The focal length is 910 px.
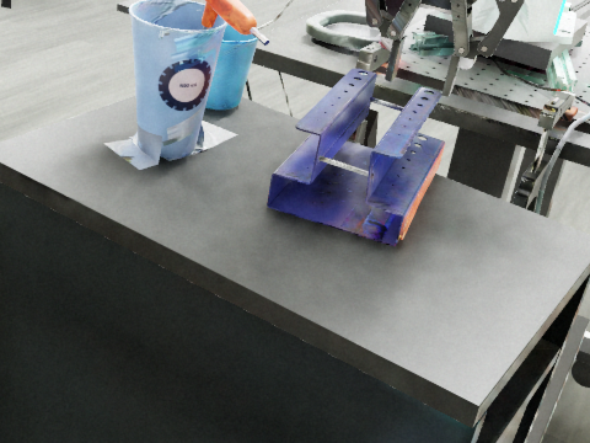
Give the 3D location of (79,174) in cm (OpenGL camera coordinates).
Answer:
(-19.3, 4.2, -81.0)

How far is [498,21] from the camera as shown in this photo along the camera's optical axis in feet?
2.499

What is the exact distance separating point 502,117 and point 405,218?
35.0cm

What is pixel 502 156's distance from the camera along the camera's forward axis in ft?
4.218

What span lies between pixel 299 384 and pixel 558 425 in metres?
1.623

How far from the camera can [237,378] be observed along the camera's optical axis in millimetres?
744

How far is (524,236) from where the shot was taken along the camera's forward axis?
0.843 meters

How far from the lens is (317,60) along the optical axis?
1.160m

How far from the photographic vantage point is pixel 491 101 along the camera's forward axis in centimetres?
110.5

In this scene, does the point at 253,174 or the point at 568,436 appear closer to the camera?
the point at 253,174

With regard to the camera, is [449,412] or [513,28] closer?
[449,412]

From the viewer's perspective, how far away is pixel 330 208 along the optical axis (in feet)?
2.707

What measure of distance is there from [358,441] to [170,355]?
186 mm

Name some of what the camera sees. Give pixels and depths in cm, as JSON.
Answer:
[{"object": "blue metal rack", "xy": [357, 206], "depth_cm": 83.8}, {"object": "blue cup", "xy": [184, 51], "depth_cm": 79.6}]

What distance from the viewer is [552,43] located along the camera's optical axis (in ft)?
3.856

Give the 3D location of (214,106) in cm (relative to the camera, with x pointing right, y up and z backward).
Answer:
(-8.7, 12.4, -98.0)

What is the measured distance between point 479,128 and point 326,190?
30.0 centimetres

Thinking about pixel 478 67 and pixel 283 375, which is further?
pixel 478 67
